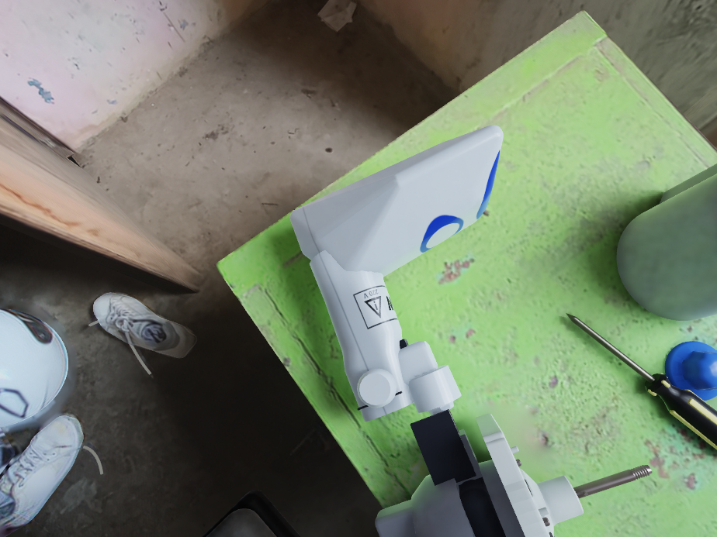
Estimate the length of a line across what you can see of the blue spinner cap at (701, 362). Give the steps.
Real size ≈ 4.8 cm
Edges: (688, 389), (710, 345)
Apparent size = √((710 − 688)² + (389 − 345)²) = 49 px
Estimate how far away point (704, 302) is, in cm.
33.1
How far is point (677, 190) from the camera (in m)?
0.38
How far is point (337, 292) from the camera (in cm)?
32.1
